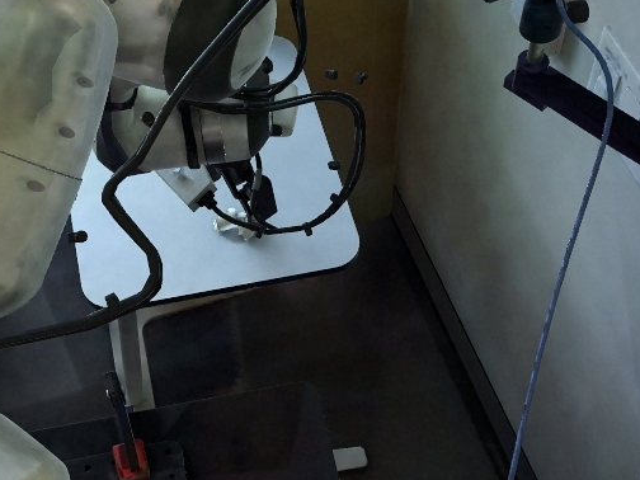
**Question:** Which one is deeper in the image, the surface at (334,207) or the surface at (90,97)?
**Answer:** Of the surface at (90,97) and the surface at (334,207), the more remote from the camera is the surface at (334,207).

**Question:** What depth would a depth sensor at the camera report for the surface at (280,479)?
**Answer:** The surface at (280,479) lies at roughly 1033 mm from the camera.

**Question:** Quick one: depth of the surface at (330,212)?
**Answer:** Relative to the camera, the surface at (330,212) sits at a depth of 1171 mm.

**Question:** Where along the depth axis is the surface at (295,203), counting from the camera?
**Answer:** From the viewpoint of this photo, the surface at (295,203) is 1439 mm away.

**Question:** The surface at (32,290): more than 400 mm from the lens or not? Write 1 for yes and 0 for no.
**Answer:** 1

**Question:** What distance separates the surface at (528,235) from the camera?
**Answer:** The range from the camera to the surface at (528,235) is 1514 mm.

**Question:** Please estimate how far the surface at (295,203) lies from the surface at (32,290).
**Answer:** The actual distance between the surface at (295,203) and the surface at (32,290) is close to 830 mm.

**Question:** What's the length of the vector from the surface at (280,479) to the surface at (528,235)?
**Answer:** In the real scene, the surface at (280,479) and the surface at (528,235) are separated by 622 mm, point to point.

